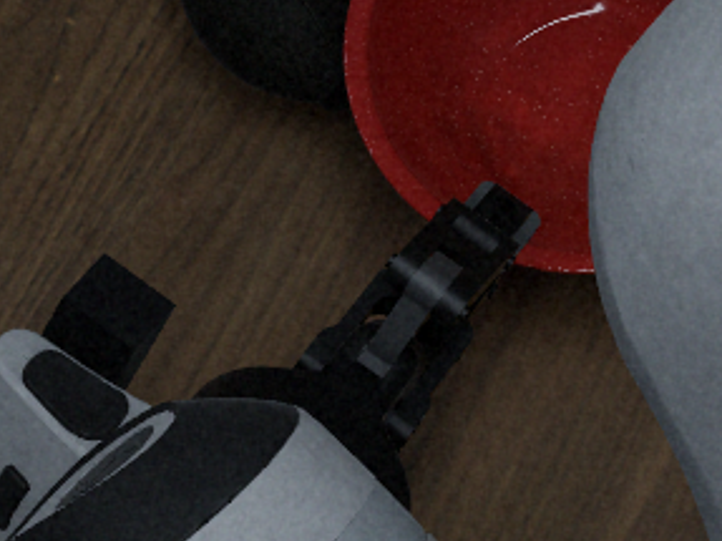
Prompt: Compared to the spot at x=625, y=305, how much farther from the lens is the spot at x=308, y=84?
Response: 0.57 m

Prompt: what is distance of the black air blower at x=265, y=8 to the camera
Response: 1.57 m

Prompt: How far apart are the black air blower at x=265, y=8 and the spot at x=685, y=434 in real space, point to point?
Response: 0.58 m

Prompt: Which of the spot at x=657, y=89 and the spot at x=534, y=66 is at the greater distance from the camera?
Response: the spot at x=534, y=66

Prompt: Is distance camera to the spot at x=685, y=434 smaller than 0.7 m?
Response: no

